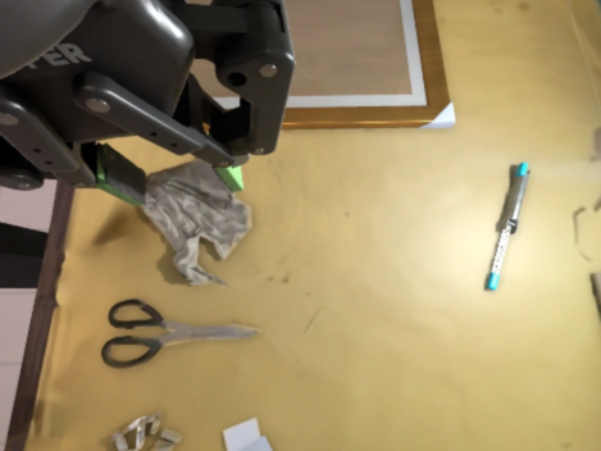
distance camera the scissors located at column 246, row 332
About 13.1 inches

I'm trying to figure out if the grey cloth rag located at column 195, row 203 or pixel column 69, row 83 is closer to the camera. Which?
Pixel column 69, row 83

With pixel column 131, row 91 as zero, what's the depth of pixel column 17, row 263?
About 25.6 inches

how much further back is pixel column 187, row 108 compared to pixel column 153, row 62
About 1.3 inches

From where the camera stands, is pixel column 108, row 149 or pixel column 82, row 92 closer?
Pixel column 82, row 92

Calculate the distance from the grey cloth rag located at column 195, row 203 to the scissors located at column 246, row 332.
About 6.9 inches

Calculate the distance from pixel column 153, row 62 to pixel column 69, row 83.
About 1.0 inches

